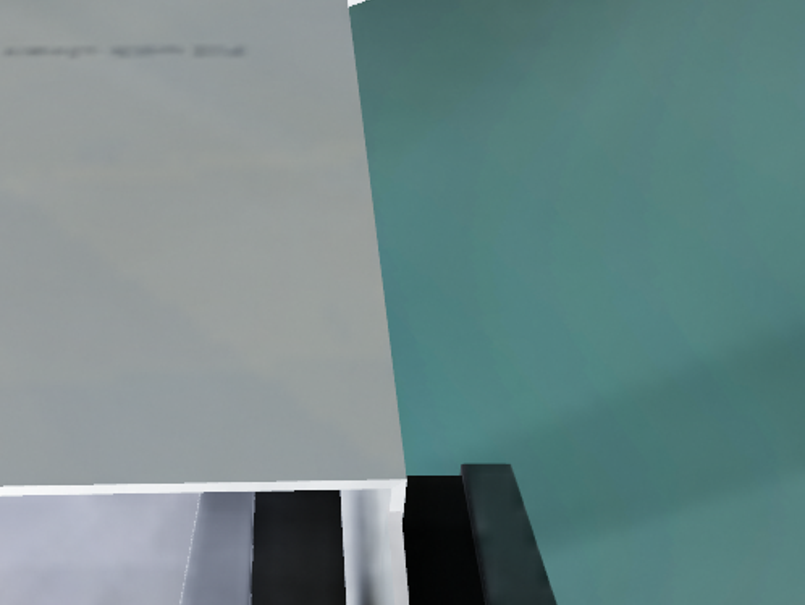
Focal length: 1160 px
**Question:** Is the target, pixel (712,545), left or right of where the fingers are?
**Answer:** right

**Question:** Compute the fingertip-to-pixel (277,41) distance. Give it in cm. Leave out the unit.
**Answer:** 5.1

